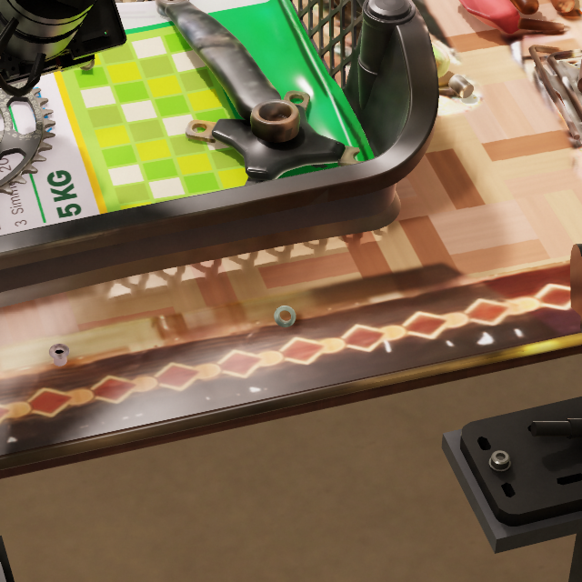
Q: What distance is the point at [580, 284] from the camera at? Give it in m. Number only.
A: 1.1
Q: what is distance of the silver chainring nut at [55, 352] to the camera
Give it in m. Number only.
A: 1.2
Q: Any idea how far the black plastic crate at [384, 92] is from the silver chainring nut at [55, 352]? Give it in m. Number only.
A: 0.3
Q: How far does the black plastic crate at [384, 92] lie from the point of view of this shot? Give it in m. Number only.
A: 1.3
